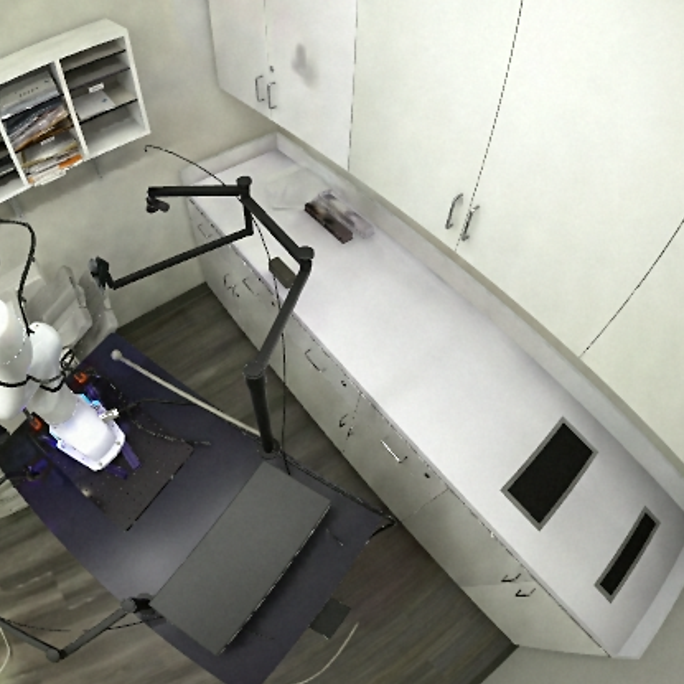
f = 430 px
Is the cupboard door near x=304, y=18 farther from the camera than point x=449, y=318, or is it the other way around?

point x=449, y=318

Estimate the camera's range to point x=414, y=150. (in millimeters) Digits only.

1029

camera to the dark grey box near x=208, y=600 distance pls
(in millimeters) Digits only.

829

Based on this photo, what's the distance between the dark grey box near x=208, y=600 and the cupboard door near x=304, y=18, in millimeters? Digits only.

1570

